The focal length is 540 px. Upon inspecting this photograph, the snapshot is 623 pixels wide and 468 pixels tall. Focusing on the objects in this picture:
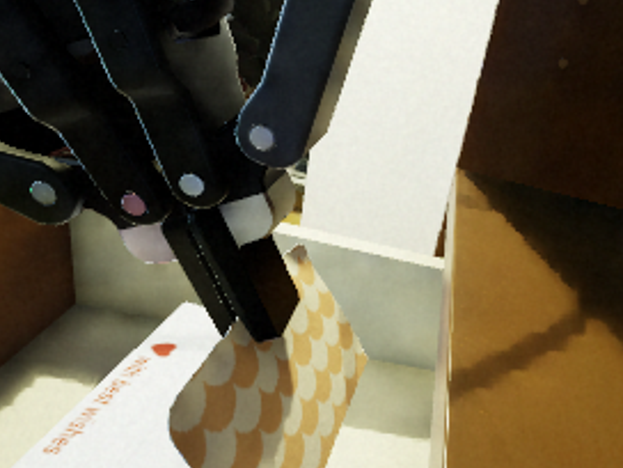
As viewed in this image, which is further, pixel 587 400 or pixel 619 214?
pixel 619 214

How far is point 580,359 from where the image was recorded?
154 mm

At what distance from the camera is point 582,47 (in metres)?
0.254

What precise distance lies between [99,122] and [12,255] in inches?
7.74

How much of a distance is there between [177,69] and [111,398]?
0.325 feet

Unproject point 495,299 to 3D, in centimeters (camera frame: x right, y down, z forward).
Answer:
(6.6, 2.3, 18.1)

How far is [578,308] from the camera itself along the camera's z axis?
180 mm

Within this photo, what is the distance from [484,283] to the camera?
190mm

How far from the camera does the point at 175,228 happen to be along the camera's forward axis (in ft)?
0.467

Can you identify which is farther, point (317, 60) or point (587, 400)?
point (587, 400)

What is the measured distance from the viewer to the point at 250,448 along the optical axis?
0.447 ft

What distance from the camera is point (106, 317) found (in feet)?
1.168

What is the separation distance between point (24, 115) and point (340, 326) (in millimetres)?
103

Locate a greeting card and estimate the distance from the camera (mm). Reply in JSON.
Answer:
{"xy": [188, 446], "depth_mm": 121}

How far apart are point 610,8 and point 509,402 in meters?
0.215

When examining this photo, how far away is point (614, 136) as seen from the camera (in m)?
0.267

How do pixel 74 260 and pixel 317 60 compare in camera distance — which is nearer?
pixel 317 60

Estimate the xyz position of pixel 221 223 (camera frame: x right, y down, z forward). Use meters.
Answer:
(-0.016, -0.002, 0.139)
